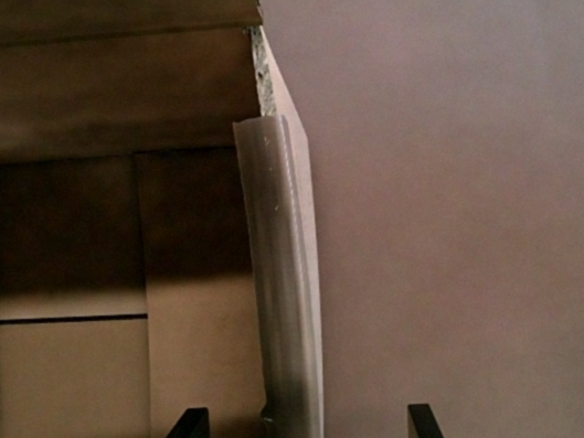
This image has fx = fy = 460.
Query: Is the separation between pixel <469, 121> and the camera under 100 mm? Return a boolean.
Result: False
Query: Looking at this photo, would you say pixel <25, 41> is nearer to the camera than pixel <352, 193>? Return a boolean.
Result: True
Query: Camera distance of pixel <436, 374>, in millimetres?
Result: 310 mm.
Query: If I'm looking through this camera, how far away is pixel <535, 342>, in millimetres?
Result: 302 mm.
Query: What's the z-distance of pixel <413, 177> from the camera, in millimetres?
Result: 306 mm.
